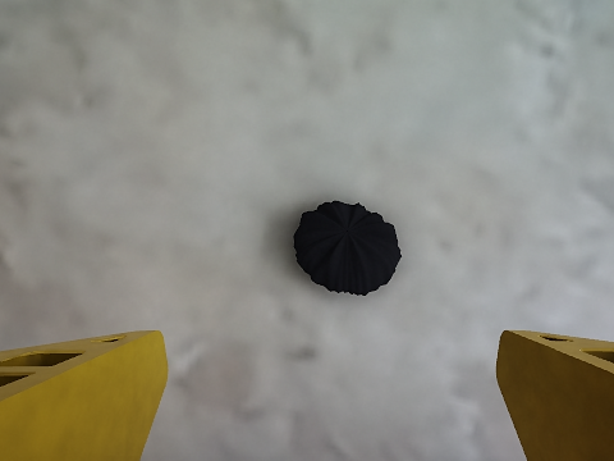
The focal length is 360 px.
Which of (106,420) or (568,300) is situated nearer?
(106,420)

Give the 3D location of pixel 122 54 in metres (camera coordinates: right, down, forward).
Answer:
(-0.107, -0.103, 0.217)

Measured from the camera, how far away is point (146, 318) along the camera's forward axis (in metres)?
0.212

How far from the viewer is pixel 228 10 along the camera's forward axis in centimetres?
21.4

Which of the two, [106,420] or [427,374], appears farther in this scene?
[427,374]

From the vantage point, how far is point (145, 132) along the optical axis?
0.705 feet

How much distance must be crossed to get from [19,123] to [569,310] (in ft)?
1.103

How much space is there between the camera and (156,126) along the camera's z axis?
21.4cm

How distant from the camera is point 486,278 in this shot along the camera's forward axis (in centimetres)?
20.2

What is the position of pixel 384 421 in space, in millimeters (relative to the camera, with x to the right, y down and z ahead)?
(45, 109, 203)

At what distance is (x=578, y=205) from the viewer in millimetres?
200

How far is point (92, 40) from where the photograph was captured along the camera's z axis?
218 millimetres

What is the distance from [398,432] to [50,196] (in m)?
0.242

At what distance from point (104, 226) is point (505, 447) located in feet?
0.863

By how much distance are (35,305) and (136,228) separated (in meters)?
0.073

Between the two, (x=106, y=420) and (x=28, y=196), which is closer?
(x=106, y=420)

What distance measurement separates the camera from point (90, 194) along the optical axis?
0.216 meters
